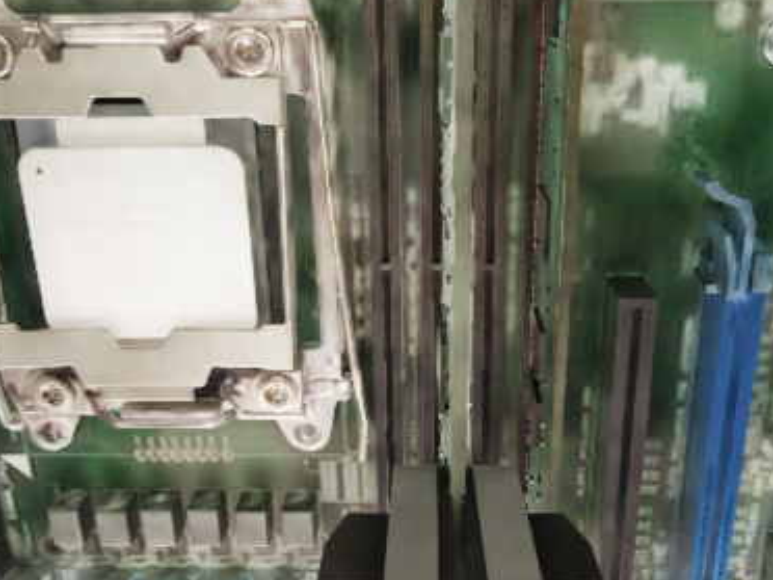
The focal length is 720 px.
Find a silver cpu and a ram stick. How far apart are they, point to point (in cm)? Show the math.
Silver cpu: pixel (123, 200), depth: about 13.4 cm
Ram stick: pixel (551, 129), depth: about 11.9 cm
Difference in the image plane: about 7.7 cm
Depth difference = 13.4 - 11.9 = 1.5 cm
Total distance = sqrt(difference in the image plane^2 + depth difference^2) = sqrt(7.7^2 + 1.5^2) = 7.8 cm
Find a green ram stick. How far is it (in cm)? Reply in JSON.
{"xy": [464, 13], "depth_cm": 6.4}
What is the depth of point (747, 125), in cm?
13.7
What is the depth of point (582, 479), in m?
0.16
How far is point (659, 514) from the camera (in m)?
0.16
